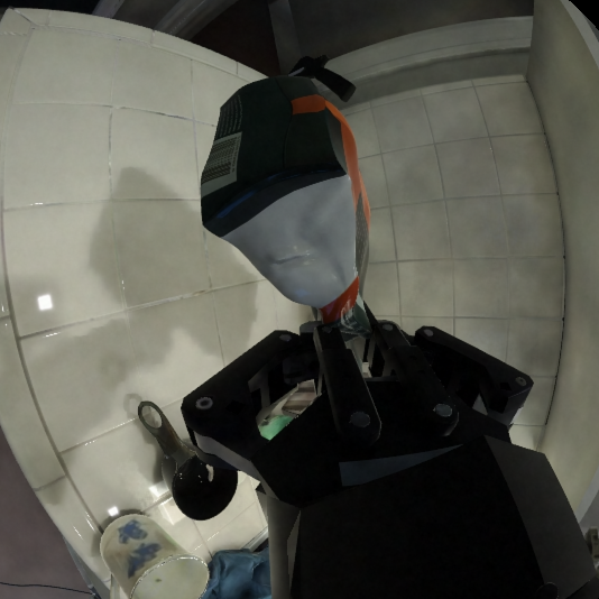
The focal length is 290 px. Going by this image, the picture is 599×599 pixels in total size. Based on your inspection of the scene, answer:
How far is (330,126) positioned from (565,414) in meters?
0.53

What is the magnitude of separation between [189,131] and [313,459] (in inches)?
14.43

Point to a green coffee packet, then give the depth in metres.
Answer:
(296, 178), 0.099 metres

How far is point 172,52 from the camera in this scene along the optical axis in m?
0.26

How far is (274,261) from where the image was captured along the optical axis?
0.356 feet

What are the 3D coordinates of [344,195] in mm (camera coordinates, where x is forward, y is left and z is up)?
(101, -17, 37)

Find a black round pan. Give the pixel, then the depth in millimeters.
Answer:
[190, 469], 290 millimeters

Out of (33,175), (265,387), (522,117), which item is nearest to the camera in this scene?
(265,387)

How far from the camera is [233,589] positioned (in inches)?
10.69

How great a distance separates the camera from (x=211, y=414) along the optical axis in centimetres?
7.8

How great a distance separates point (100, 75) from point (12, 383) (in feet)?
1.04

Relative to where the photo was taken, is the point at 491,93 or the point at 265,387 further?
the point at 491,93

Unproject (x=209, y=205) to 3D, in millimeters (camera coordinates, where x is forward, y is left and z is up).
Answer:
(109, 36, 38)

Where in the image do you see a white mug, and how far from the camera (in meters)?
(131, 550), 0.160 meters

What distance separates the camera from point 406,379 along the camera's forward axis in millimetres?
88

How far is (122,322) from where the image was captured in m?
0.24

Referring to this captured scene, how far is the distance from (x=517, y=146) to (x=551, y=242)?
178 mm

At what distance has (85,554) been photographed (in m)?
0.16

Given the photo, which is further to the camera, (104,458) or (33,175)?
(104,458)

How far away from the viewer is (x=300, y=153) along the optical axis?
0.10 m
